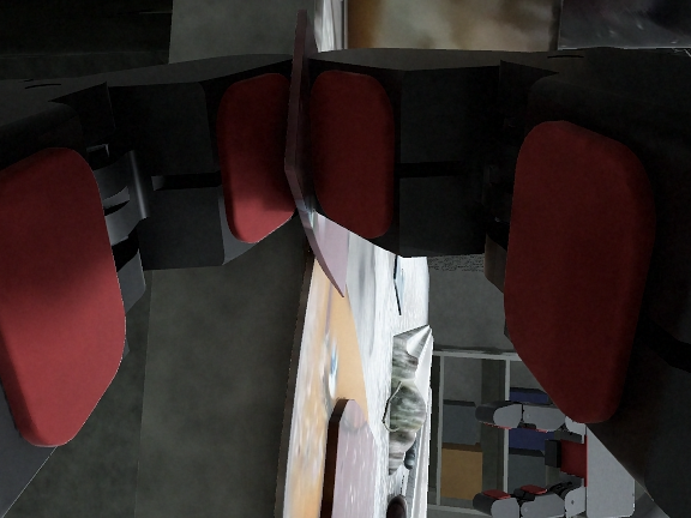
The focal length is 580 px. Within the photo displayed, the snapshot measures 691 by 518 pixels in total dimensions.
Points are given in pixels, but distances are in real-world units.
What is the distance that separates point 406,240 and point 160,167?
2.03 inches

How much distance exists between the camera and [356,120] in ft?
0.392

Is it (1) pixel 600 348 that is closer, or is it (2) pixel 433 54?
(1) pixel 600 348

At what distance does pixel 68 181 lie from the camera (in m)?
0.071

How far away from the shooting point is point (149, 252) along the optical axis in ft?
0.392

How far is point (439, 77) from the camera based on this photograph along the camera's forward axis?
0.109m

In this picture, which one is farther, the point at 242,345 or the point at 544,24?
the point at 544,24

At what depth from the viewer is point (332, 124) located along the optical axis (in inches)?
5.04

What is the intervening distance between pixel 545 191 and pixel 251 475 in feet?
0.427

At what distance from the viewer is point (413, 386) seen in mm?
532

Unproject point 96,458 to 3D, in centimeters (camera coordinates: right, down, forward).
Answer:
(-19.7, 15.8, 45.0)

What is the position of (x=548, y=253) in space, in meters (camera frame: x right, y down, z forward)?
(0.025, -0.001, 0.075)

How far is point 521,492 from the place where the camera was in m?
0.898

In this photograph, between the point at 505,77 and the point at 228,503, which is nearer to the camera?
the point at 505,77

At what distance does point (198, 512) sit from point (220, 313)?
5.9 cm

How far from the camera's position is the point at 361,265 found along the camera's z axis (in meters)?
0.301

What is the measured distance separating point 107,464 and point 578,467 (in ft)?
2.471
